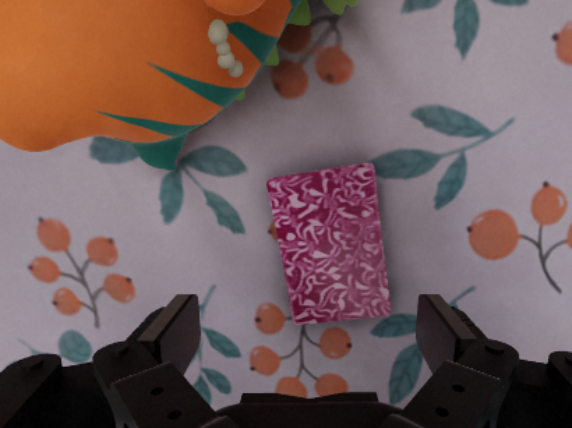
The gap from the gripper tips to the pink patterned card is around 6.3 centimeters.
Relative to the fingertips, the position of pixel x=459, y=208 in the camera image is higher.
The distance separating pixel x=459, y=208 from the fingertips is 10.9 centimeters.
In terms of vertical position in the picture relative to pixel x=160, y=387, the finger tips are further up.
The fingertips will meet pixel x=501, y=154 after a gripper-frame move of 10.3 centimeters to the right, 6.0 centimeters up and 6.1 centimeters forward.
